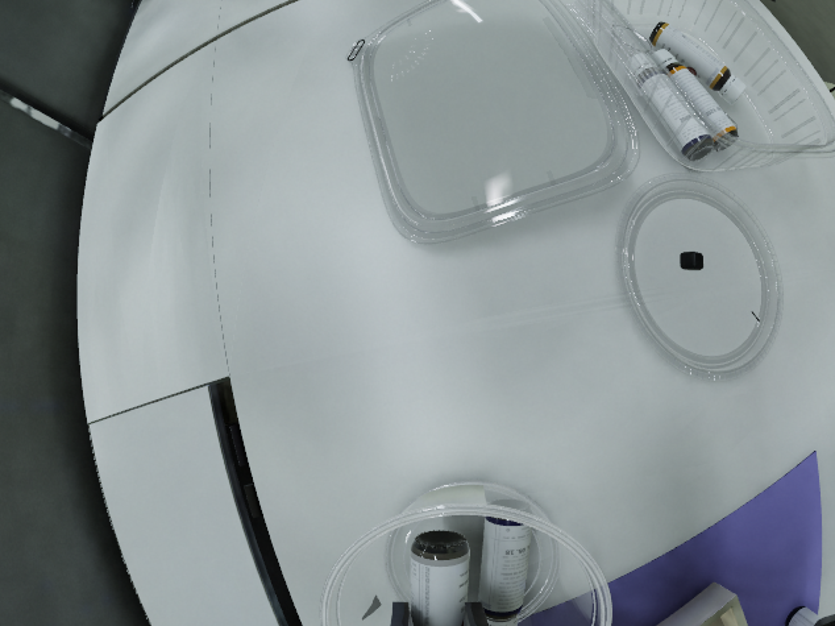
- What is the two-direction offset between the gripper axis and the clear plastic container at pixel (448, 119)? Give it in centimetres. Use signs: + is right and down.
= [+0.8, -24.8]
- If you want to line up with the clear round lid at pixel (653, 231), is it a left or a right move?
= right
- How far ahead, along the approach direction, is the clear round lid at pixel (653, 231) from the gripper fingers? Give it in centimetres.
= 3.3
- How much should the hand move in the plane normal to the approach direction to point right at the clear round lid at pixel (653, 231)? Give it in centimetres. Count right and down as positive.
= [+12.4, -18.6]
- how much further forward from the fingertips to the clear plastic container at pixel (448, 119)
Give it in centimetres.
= 3.5
